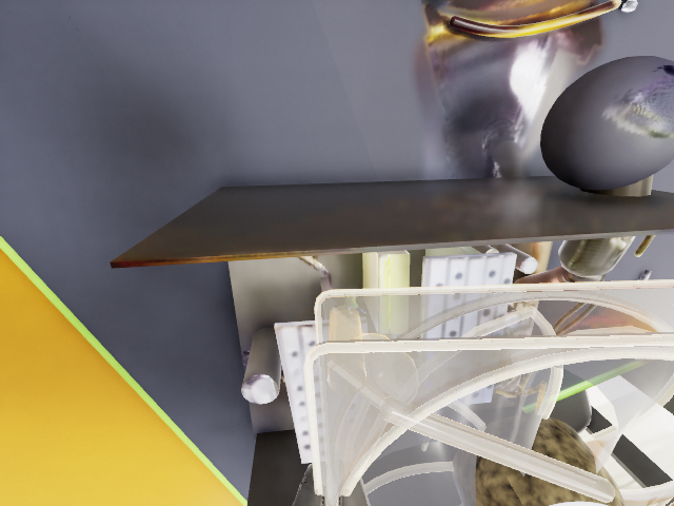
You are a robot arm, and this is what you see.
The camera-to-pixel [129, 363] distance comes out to 17 cm.
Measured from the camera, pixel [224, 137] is 13 cm away.
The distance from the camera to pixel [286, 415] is 18 cm.
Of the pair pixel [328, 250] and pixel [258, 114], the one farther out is pixel [258, 114].
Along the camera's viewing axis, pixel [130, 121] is 13 cm out.
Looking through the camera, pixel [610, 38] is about 14 cm away.
